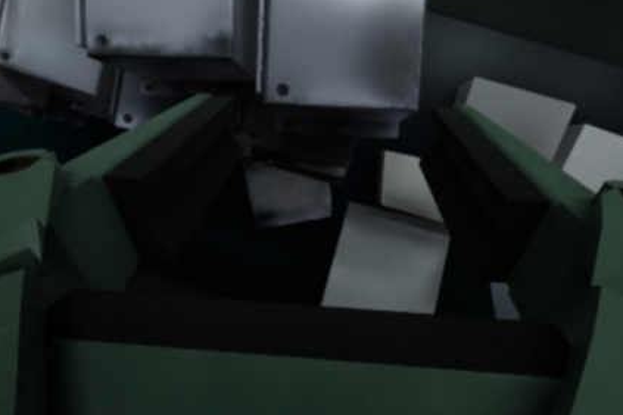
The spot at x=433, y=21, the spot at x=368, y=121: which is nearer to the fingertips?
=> The spot at x=368, y=121
